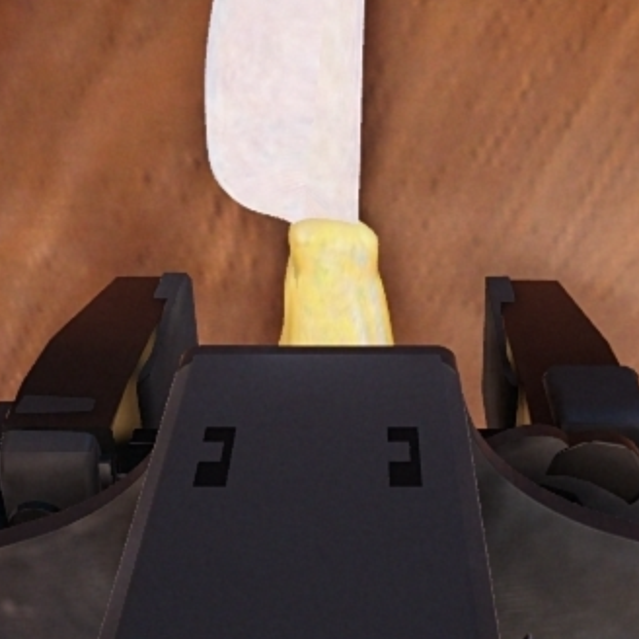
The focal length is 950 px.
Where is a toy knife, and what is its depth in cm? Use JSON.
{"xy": [293, 123], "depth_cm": 15.8}
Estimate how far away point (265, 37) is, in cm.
15.2
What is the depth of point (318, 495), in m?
0.08
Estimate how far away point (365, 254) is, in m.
0.17
